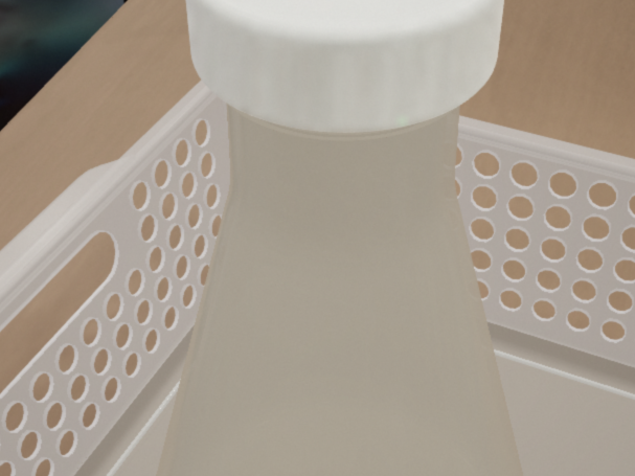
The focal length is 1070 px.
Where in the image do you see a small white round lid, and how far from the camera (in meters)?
(355, 1), 0.169 meters

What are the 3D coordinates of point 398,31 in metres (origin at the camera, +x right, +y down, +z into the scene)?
(0.012, -0.031, 0.162)

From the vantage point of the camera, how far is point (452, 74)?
171 mm

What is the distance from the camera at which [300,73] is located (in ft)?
0.543

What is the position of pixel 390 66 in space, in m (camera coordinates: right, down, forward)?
(0.011, -0.026, 0.164)

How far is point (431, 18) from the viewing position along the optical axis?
6.44 inches

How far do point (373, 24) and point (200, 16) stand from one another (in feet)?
0.098

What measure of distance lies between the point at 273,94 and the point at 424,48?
0.025 meters

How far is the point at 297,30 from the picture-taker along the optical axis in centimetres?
16.2

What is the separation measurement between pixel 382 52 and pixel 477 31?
18 mm

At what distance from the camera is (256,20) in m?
0.164

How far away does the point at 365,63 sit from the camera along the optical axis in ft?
0.536

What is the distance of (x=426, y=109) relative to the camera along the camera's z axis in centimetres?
17.2

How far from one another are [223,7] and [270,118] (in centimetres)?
1.9

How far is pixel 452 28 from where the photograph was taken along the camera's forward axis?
0.542 ft
